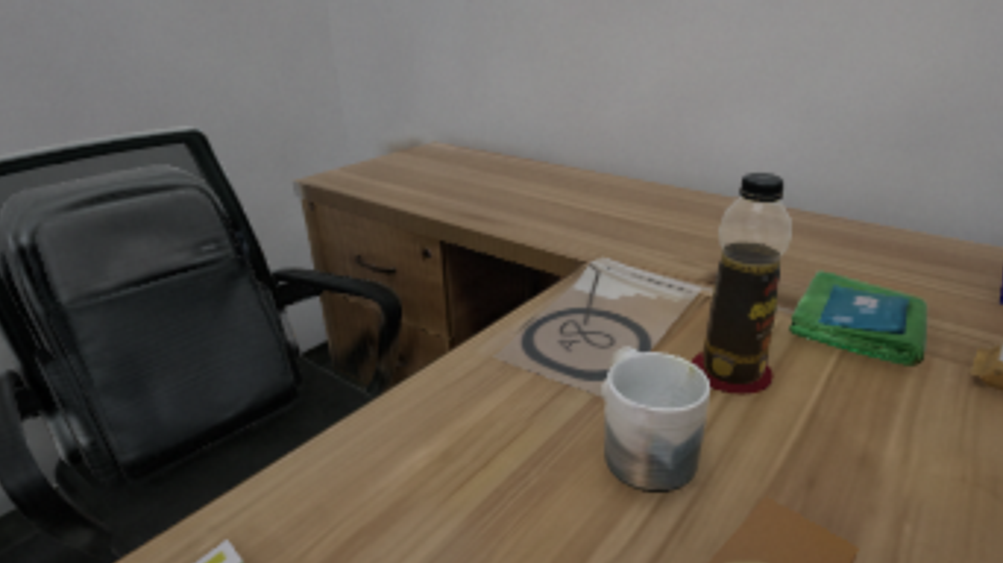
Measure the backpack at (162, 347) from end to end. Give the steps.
Actual span ~ 48.3 cm
Endpoints: (83, 179), (209, 445)
Apparent span = sqrt((209 - 83)**2 + (445 - 179)**2) = 294 px
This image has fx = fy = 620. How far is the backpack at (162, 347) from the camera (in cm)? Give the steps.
Depth = focal length * actual span / apparent span = 620 * 48.3 / 294 = 101.9 cm
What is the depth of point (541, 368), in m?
0.73
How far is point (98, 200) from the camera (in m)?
0.98
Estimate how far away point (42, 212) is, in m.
0.94
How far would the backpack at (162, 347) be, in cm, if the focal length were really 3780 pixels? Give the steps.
Depth = focal length * actual span / apparent span = 3780 * 48.3 / 294 = 621.0 cm
